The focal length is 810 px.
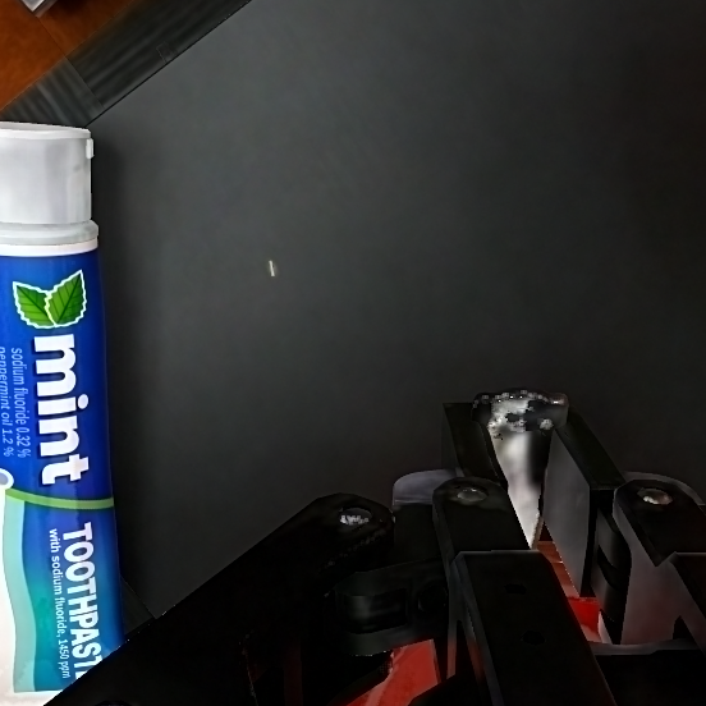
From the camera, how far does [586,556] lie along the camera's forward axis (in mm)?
136

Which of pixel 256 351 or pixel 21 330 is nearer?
pixel 21 330

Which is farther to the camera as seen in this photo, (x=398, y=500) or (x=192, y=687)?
(x=398, y=500)

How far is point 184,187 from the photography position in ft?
0.721

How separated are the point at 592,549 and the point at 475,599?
50 millimetres

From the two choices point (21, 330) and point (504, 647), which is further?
point (21, 330)

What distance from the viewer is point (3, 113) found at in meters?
0.925

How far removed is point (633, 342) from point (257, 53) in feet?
0.423

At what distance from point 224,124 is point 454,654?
0.158m

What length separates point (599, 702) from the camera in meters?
0.077

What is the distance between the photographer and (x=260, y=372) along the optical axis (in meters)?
0.231

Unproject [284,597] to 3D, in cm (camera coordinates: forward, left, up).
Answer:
(10.1, 0.9, -3.1)

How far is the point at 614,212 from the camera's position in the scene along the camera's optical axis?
0.221m

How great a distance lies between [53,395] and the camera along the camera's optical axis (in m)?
0.201

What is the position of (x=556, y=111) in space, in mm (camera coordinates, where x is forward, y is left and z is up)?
(215, -53, 63)

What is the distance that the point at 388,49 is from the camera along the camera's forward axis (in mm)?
212

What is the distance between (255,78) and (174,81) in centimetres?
2.1
